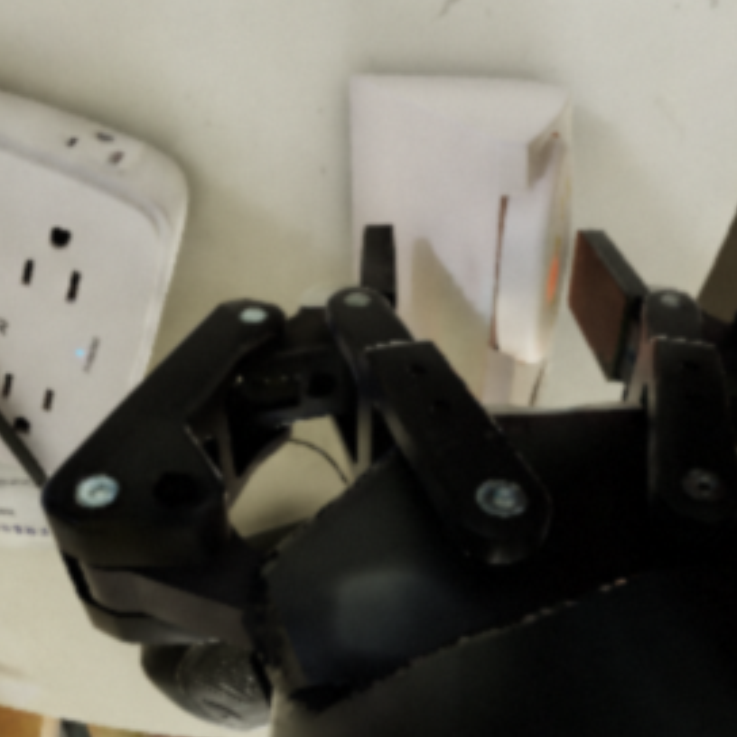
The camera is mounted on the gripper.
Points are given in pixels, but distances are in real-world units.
| the spot at (711,499)–the spot at (464,334) distance | 9.3 centimeters |
| the spot at (107,529) distance from viewpoint | 7.8 centimeters |
| sensor-to-spot at (464,334) distance | 16.4 centimeters |
| est. distance the spot at (60,245) to the spot at (448,445) | 12.0 centimeters |
| straight-line distance the spot at (107,529) to the spot at (353,627) | 3.1 centimeters |
| depth to the spot at (448,445) | 8.6 centimeters |
